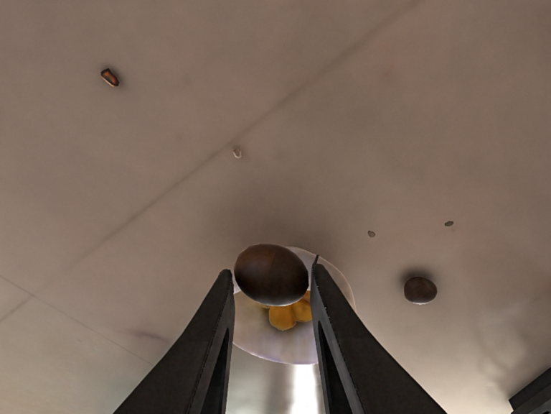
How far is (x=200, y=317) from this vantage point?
74 millimetres

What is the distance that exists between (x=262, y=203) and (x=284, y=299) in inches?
5.36

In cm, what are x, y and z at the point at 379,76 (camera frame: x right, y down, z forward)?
(6.2, -7.8, 15.9)

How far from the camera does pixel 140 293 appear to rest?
330mm

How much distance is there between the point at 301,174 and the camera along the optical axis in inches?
8.04

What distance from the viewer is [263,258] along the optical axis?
0.09 meters

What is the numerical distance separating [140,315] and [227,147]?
290 mm

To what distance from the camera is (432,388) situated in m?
0.37

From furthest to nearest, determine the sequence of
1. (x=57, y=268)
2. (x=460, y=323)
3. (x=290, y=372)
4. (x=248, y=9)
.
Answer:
(x=290, y=372), (x=57, y=268), (x=460, y=323), (x=248, y=9)

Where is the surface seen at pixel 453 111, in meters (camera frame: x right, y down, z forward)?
(0.111, -0.060, 0.165)

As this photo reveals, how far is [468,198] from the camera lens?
0.20m

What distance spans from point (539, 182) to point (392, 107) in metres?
0.12

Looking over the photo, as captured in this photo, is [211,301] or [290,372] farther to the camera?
[290,372]

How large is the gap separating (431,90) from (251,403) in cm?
56.1

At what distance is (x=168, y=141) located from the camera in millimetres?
204

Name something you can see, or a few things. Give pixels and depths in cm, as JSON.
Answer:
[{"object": "brown chestnut", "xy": [285, 276], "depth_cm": 9.3}, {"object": "yellow kernel", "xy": [277, 320], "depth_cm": 24.9}]

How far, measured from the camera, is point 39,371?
0.55 m

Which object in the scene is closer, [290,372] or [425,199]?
[425,199]
